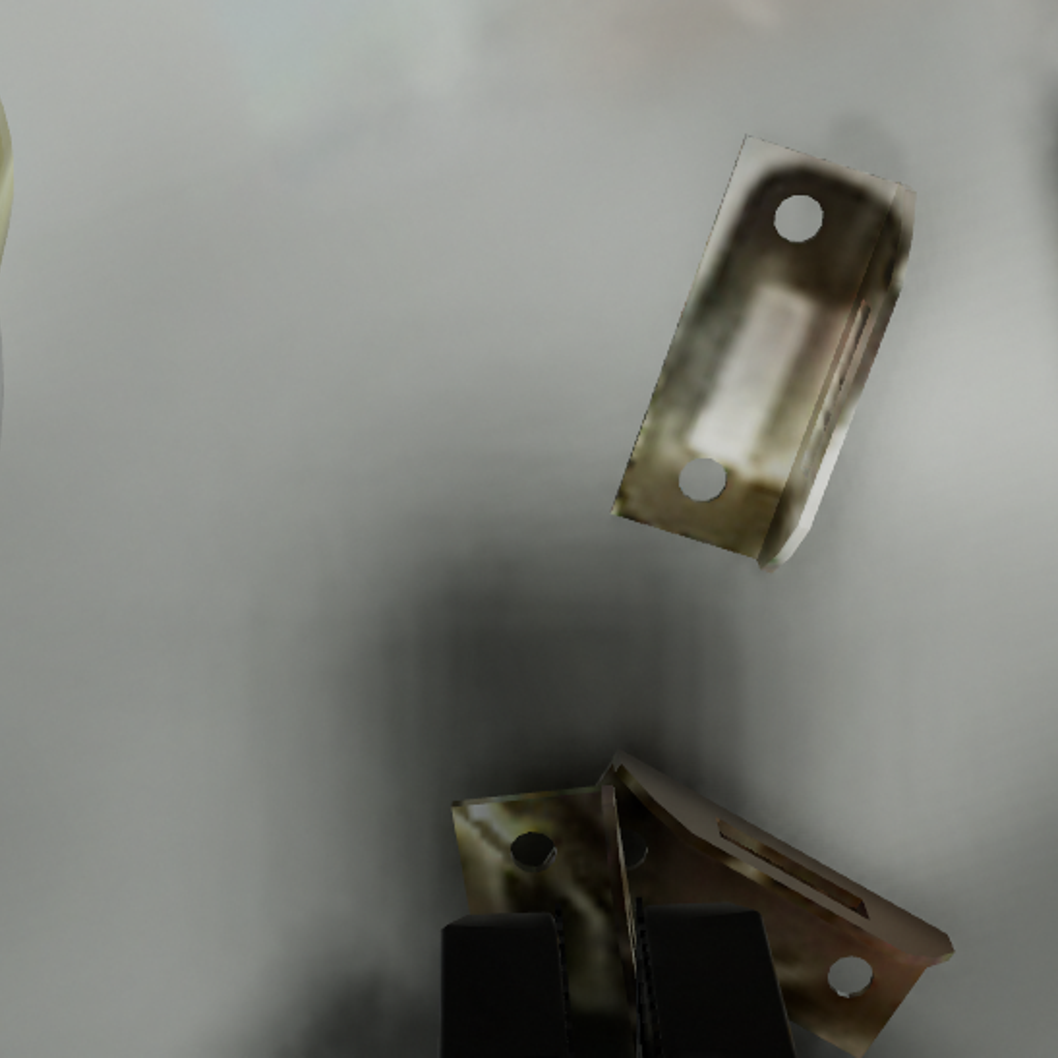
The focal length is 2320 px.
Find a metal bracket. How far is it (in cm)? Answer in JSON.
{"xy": [797, 372], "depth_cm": 22.6}
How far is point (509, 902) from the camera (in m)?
0.238
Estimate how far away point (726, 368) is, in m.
0.226
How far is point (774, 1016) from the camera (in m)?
0.151
